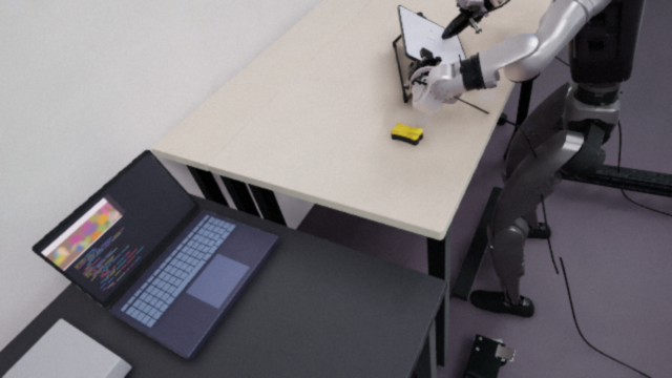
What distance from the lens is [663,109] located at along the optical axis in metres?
1.967

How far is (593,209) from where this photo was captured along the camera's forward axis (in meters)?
1.647

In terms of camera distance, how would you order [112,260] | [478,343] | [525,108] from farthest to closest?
1. [525,108]
2. [478,343]
3. [112,260]

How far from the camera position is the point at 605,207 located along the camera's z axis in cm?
164.4

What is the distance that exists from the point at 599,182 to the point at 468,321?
0.777m

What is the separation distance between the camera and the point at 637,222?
1.573 m

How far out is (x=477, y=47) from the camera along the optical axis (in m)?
1.165

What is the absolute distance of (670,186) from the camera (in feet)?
4.944

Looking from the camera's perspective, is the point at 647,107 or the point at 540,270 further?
the point at 647,107

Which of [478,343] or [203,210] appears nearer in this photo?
[203,210]

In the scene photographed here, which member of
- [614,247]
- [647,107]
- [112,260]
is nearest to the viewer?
[112,260]

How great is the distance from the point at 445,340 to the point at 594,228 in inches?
32.48

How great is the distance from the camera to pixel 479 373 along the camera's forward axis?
1.200m

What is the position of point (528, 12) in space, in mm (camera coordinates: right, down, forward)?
(577, -530, 1255)

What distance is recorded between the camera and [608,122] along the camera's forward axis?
984 millimetres

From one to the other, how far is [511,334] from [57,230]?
4.287 ft

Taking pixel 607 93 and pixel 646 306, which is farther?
pixel 646 306

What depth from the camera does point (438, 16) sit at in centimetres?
134.2

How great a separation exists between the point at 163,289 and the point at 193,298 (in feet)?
0.271

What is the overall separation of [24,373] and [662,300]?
1736 millimetres

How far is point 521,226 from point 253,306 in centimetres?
78.3

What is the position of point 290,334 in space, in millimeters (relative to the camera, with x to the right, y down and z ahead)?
(-87, 277, 797)

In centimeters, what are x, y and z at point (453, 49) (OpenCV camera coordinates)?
(31.4, -37.3, 112.3)
